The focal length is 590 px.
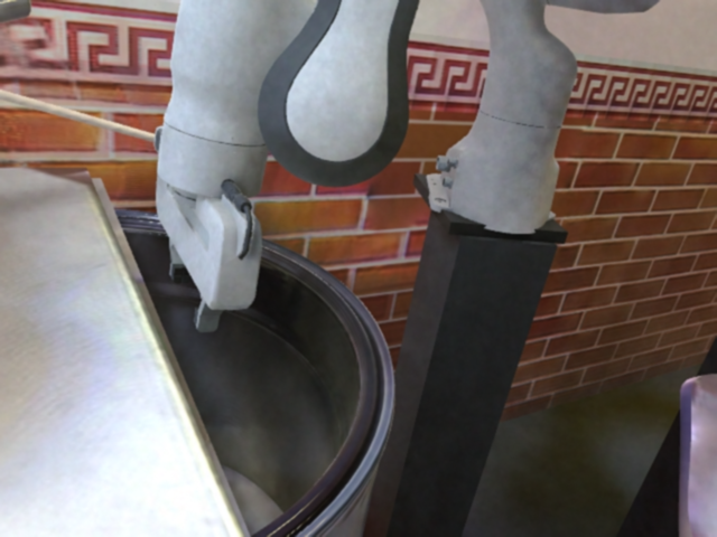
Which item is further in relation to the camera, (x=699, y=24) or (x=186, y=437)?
(x=699, y=24)

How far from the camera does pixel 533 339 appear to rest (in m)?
1.56

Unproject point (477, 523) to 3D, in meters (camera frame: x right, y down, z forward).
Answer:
(0.271, 0.578, 1.339)

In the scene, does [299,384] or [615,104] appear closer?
[299,384]

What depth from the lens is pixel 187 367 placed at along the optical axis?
0.79 m

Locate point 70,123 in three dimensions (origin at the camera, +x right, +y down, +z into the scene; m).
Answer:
(-0.389, -0.195, 0.795)

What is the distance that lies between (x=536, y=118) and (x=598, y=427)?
50.20 inches

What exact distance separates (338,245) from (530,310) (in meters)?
0.40

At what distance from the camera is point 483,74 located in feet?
3.56

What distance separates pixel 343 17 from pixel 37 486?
0.32 meters

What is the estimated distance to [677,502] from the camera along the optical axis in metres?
1.18

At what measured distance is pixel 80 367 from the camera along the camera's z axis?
0.40 m

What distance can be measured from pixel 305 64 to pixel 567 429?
158.2cm

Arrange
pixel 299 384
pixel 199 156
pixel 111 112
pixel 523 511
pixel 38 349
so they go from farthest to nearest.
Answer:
pixel 523 511
pixel 111 112
pixel 299 384
pixel 199 156
pixel 38 349

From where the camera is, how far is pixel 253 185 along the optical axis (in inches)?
19.48

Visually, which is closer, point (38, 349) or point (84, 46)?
point (38, 349)

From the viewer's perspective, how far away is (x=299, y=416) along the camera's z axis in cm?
70.7

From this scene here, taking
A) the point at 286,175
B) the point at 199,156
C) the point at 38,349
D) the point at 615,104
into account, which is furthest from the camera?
the point at 615,104

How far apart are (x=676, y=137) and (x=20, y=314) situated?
1.49 metres

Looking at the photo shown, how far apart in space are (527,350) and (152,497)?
54.12 inches

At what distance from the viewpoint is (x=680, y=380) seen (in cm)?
202.0

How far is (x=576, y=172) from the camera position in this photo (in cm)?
133.7

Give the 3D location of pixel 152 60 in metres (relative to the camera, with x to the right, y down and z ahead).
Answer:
(-0.282, -0.285, 0.808)
